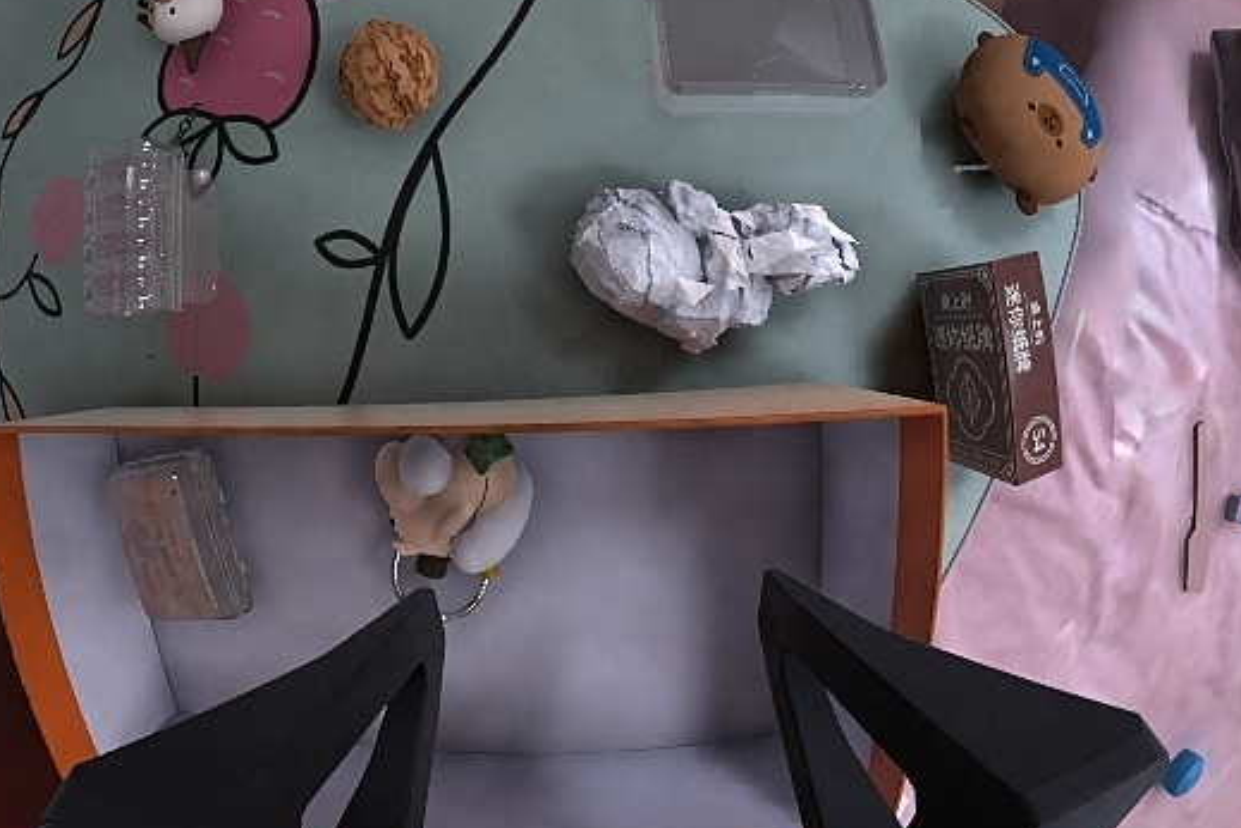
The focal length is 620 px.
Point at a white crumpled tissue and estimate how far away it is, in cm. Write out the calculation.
Pixel: (665, 254)
Edges: (571, 245), (806, 289)
Apparent size = √((806 - 571)² + (289 - 245)²) = 239 px
True size ≈ 6.0 cm
Distance = focal length × true size / apparent size = 620 × 6.0 / 239 = 15.6 cm
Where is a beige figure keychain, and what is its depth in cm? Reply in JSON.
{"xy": [474, 510], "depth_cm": 14.6}
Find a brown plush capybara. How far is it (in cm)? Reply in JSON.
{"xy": [1012, 113], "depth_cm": 14.7}
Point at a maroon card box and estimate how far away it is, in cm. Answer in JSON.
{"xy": [983, 345], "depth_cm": 14.4}
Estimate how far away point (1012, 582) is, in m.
0.255
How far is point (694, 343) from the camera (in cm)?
15.5
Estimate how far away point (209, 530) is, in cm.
16.1
